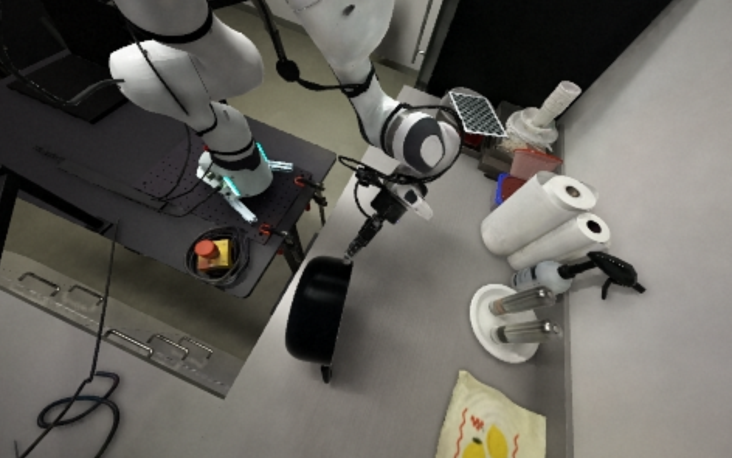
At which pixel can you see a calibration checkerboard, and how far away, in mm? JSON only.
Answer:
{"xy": [479, 115], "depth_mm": 1054}

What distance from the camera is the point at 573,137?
101.5 cm

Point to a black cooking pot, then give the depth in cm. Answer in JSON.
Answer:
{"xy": [320, 319], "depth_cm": 46.0}

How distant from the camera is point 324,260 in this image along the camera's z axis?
545mm

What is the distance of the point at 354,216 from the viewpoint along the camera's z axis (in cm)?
85.9

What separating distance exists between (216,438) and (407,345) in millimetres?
501

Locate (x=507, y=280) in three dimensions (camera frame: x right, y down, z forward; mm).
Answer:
(498, 180, 822)

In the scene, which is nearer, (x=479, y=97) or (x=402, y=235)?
(x=402, y=235)

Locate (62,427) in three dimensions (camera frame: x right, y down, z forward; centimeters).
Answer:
(-65.5, 43.0, 52.6)

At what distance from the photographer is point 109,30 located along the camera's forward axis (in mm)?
827

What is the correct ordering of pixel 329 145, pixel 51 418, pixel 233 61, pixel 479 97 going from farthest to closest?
pixel 329 145, pixel 479 97, pixel 51 418, pixel 233 61

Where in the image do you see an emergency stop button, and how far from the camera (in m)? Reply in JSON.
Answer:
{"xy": [216, 258], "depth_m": 0.635}

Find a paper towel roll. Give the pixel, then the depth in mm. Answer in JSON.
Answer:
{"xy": [529, 215], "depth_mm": 688}

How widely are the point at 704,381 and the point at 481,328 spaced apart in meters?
0.403

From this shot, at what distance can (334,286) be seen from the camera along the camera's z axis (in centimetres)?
48.6

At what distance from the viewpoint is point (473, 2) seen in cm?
94.6

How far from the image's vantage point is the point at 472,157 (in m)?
1.080

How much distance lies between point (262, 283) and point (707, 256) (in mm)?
1793

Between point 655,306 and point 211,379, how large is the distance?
1199 mm

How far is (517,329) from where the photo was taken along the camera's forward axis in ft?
2.036

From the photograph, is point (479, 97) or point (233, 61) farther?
point (479, 97)
